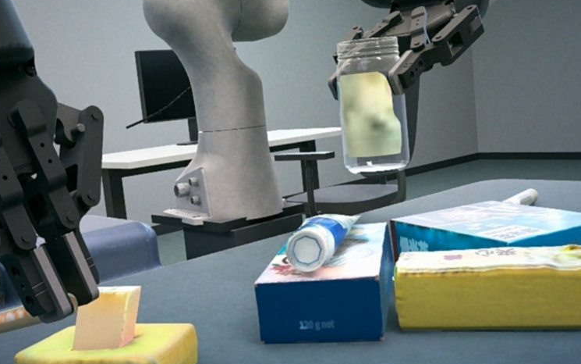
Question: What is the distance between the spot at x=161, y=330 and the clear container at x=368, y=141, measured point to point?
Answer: They're about 224 millimeters apart.

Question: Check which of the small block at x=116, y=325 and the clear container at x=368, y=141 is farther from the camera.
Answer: Probably the clear container.

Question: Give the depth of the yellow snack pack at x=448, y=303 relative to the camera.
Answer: I'd say 525 millimeters.

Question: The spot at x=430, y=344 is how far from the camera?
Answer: About 508 millimeters.

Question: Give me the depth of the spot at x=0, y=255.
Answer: It's roughly 334 millimeters from the lens.

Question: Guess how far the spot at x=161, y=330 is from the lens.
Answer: Looks like 504 millimeters.

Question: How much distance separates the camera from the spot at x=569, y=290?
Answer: I'd estimate 503 millimeters.

